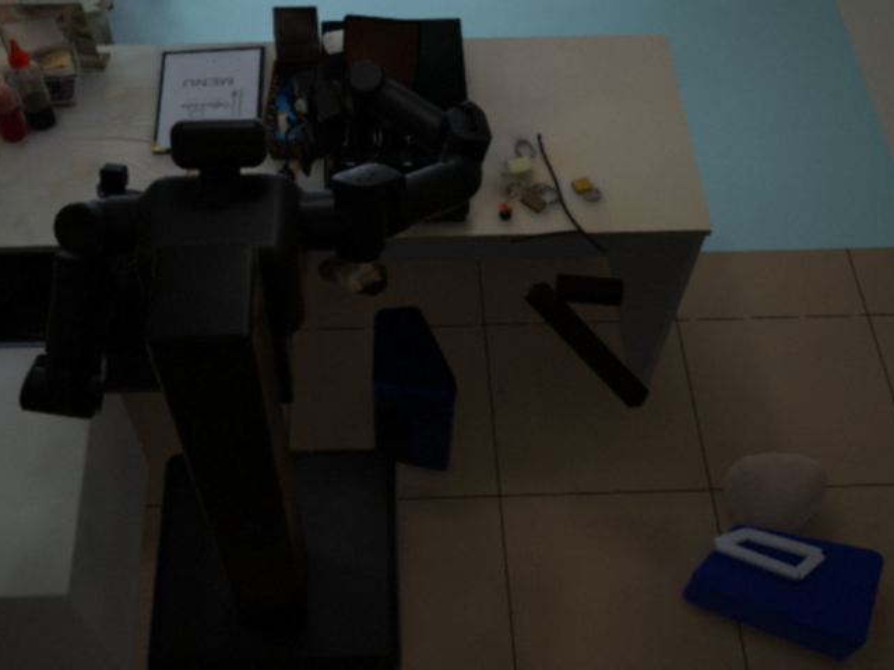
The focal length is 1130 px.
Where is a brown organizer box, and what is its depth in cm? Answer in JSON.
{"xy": [296, 24], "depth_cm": 260.7}
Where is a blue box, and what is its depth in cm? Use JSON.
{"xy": [408, 427], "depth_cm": 282.5}
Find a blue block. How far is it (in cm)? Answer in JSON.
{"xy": [834, 614], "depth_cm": 265.9}
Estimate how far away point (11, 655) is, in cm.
248.7
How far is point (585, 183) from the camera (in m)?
2.457
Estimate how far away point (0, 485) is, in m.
2.317
